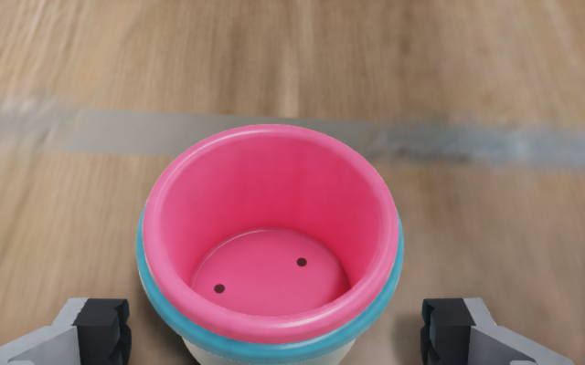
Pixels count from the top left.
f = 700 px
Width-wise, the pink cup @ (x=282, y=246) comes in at 6.0 cm.
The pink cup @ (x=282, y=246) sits 20.9 cm from the camera.
